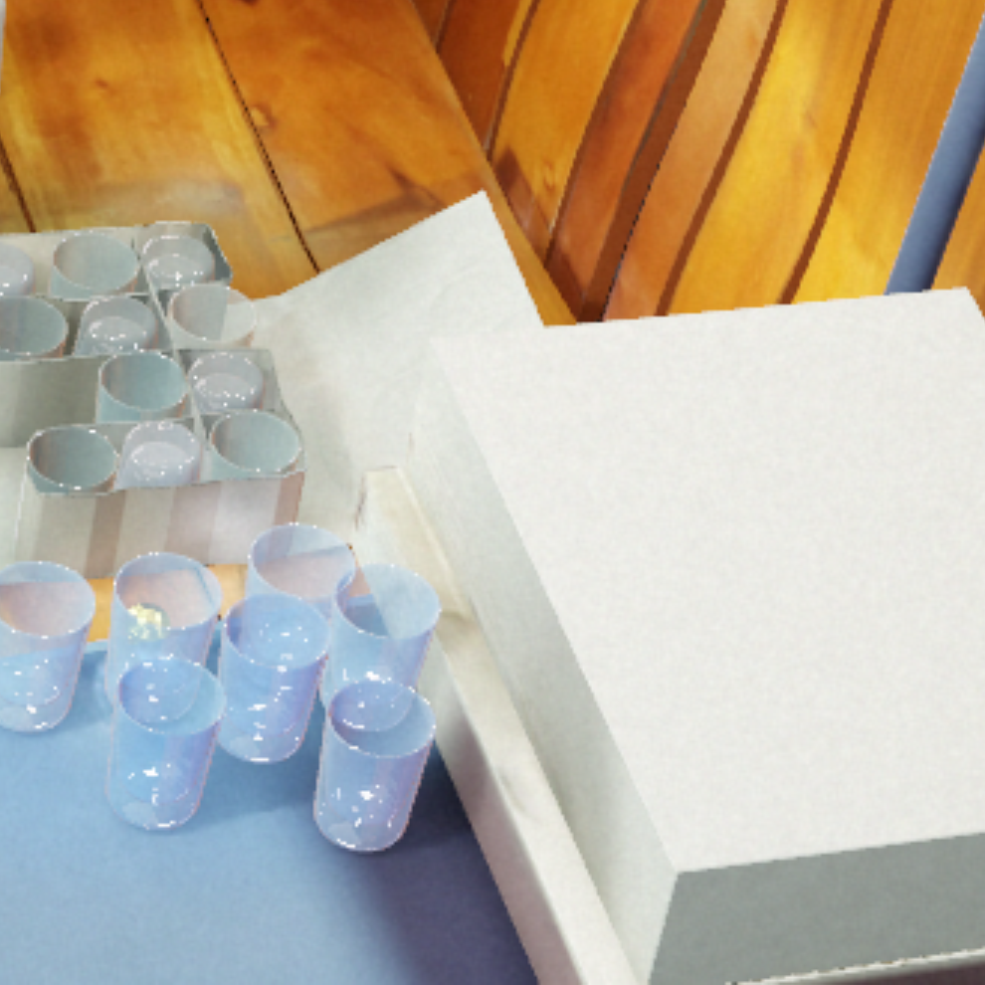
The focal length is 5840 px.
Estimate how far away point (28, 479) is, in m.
3.101
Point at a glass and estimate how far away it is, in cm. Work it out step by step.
Position in the image: (153, 699)
Edge pixels: (135, 826), (181, 660)
Size in the image = √((181 − 135)² + (826 − 660)²) = 172 px
Real size ≈ 7.6 cm
Distance from the camera = focal length × real size / size in the image = 5840 × 7.6 / 172 = 258.0 cm
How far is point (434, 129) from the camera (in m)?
3.499
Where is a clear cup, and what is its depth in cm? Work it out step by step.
Position in the image: (58, 470)
Edge pixels: (27, 461), (118, 461)
Size in the image = 118 − 27 = 91 px
Real size ≈ 4.9 cm
Distance from the camera = focal length × real size / size in the image = 5840 × 4.9 / 91 = 314.5 cm
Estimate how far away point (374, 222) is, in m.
3.421
